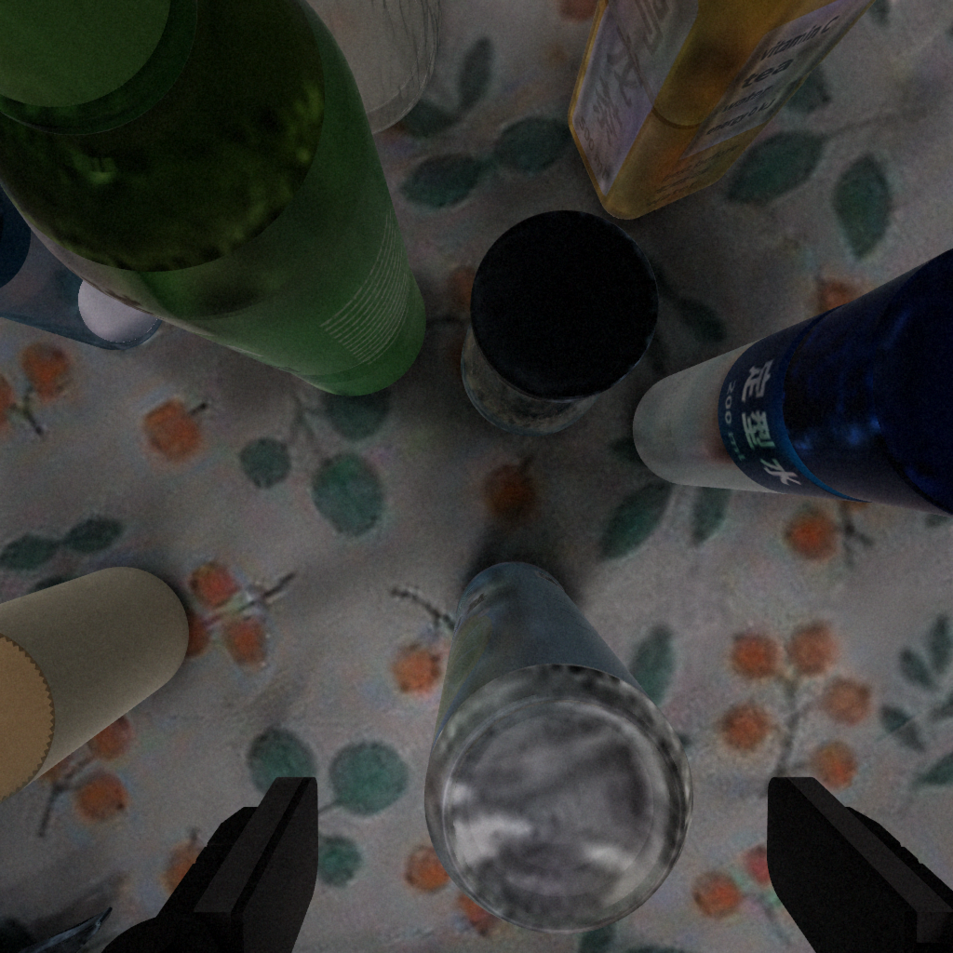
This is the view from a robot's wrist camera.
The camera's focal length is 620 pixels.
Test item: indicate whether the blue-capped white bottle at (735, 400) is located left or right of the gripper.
Right.
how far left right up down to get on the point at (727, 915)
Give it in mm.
Right 99 mm, down 134 mm.
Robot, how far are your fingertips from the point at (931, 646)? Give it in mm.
~240 mm.
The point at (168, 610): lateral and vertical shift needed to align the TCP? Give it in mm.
Left 141 mm, up 6 mm.
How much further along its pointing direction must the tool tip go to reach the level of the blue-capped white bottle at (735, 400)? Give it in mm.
~42 mm.
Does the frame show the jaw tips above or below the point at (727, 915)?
Above.
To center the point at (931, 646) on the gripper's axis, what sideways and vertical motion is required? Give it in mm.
Right 187 mm, down 14 mm.
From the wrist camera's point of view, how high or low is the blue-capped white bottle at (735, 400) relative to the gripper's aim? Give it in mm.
Up 84 mm.
